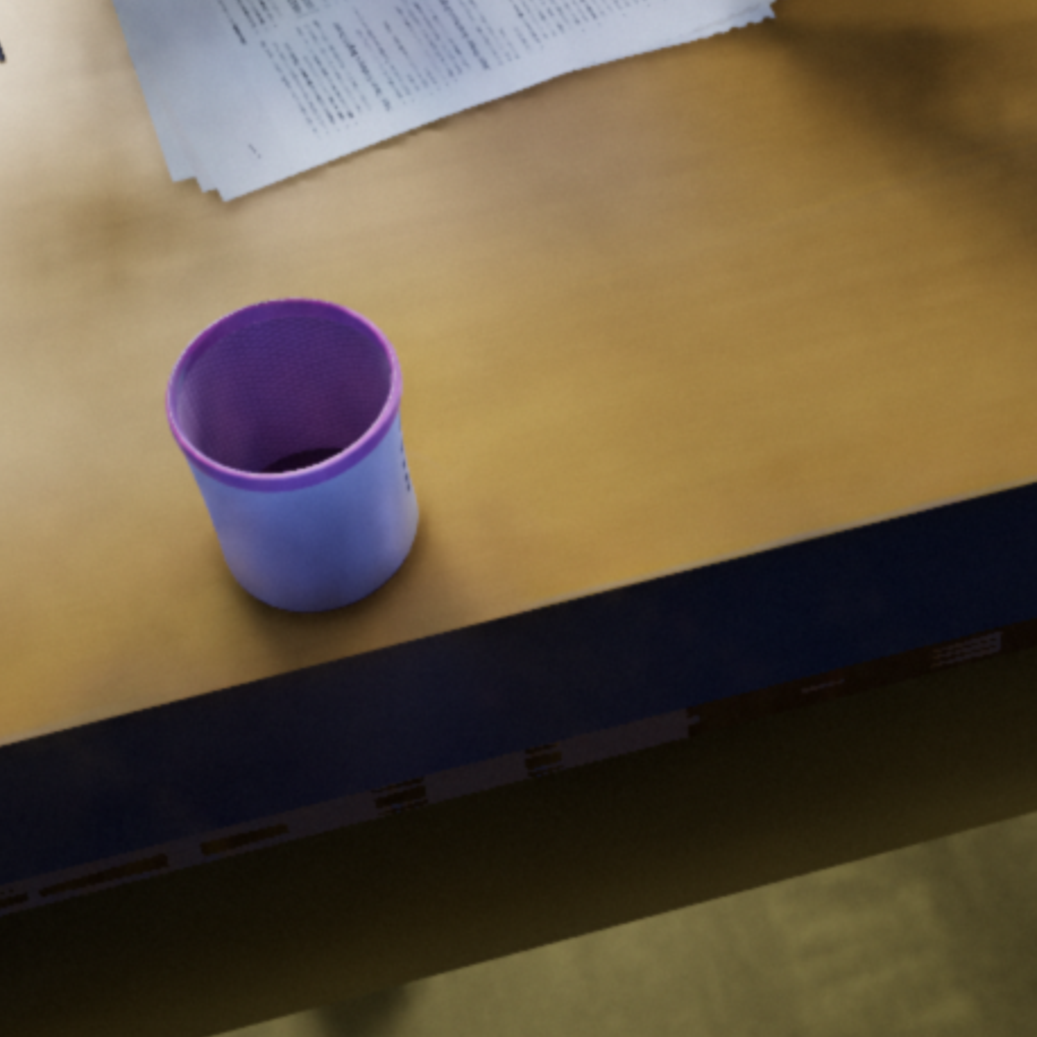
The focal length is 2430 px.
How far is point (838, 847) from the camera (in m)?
1.305
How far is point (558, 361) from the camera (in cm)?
104.7
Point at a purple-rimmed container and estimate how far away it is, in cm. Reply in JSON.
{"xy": [279, 415], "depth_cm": 99.1}
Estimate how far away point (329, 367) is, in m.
0.974
